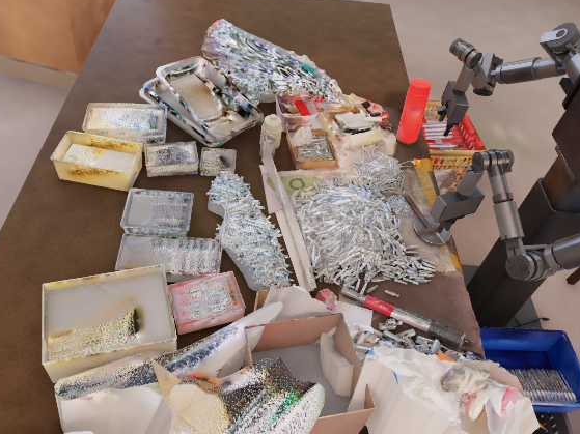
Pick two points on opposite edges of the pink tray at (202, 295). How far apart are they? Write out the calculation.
Actual span ≈ 14.4 cm
Edges: (201, 277), (213, 326)
Apparent span = √((213 - 201)² + (326 - 277)²) = 50 px
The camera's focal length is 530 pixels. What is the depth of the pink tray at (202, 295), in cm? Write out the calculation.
Depth = focal length · actual span / apparent span = 530 · 14.4 / 50 = 152.6 cm
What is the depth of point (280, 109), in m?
2.114
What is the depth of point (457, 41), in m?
1.842
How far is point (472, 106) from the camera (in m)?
3.314
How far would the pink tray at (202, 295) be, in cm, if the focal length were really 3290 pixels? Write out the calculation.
Depth = focal length · actual span / apparent span = 3290 · 14.4 / 50 = 947.5 cm
